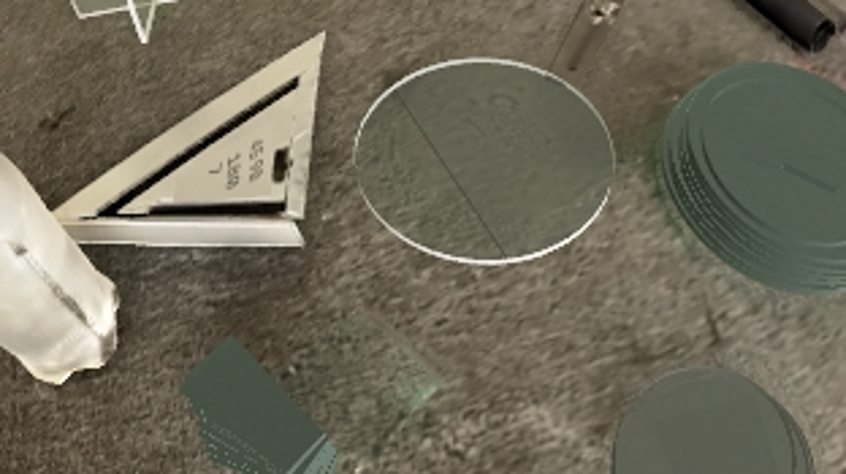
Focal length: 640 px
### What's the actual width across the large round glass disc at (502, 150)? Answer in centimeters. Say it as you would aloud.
Seventeen centimetres

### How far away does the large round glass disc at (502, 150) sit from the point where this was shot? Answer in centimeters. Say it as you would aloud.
Forty-one centimetres

